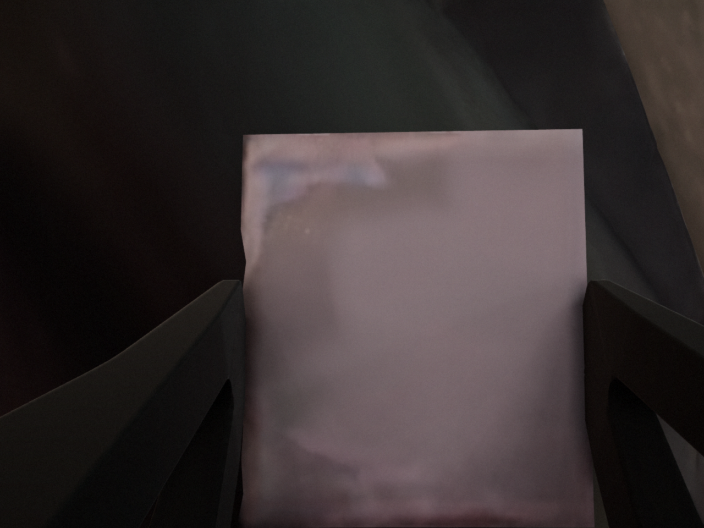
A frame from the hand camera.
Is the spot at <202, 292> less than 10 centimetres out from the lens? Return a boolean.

False

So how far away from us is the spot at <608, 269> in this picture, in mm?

247 millimetres

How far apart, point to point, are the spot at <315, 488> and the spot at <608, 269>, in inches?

6.7 inches

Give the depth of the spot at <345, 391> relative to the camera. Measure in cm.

10.6 centimetres

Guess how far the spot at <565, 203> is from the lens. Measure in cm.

10.7 centimetres

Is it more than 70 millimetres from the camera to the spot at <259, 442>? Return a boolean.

True

